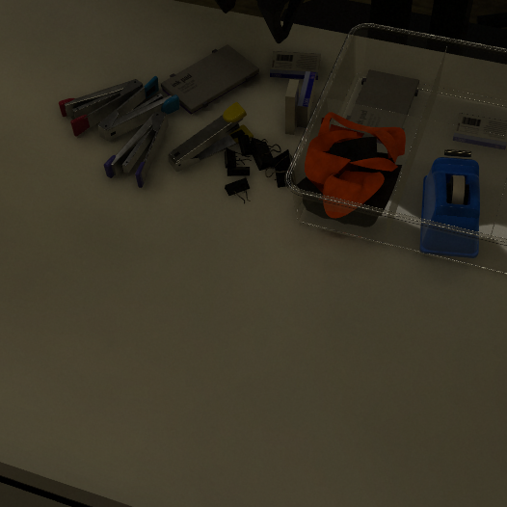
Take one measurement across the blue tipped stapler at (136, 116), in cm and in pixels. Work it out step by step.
Real size ≈ 7.6 cm
Opposite edges: (109, 140), (162, 96)
Apparent size = √((162 - 109)² + (140 - 96)²) = 69 px
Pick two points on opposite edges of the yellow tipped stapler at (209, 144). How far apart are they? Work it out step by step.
Real size ≈ 8.2 cm
Opposite edges: (175, 171), (238, 123)
Apparent size = √((238 - 175)² + (171 - 123)²) = 79 px
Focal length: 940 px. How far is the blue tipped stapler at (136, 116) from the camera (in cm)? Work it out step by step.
Depth = focal length × real size / apparent size = 940 × 7.6 / 69 = 103.5 cm
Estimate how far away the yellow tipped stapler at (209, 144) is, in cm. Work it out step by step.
Depth = focal length × real size / apparent size = 940 × 8.2 / 79 = 97.6 cm
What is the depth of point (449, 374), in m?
0.819
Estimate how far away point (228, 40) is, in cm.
108.8
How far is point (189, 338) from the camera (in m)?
0.857
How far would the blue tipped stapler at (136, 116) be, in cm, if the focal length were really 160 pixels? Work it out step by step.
Depth = focal length × real size / apparent size = 160 × 7.6 / 69 = 17.6 cm
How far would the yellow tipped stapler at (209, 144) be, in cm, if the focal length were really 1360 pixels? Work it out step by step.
Depth = focal length × real size / apparent size = 1360 × 8.2 / 79 = 141.2 cm
